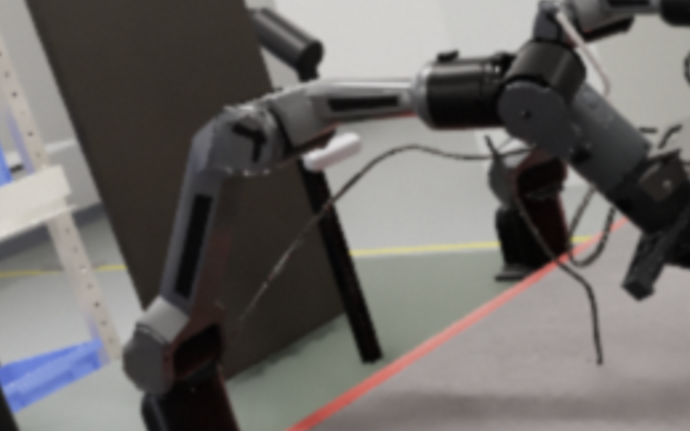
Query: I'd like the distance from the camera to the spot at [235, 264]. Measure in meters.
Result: 1.58
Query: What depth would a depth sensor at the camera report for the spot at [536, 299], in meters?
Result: 1.31
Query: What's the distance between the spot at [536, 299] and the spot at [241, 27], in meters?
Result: 0.56
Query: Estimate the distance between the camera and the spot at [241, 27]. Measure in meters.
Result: 1.62
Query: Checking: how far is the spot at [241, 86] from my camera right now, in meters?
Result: 1.61
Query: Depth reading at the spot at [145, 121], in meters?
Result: 1.51
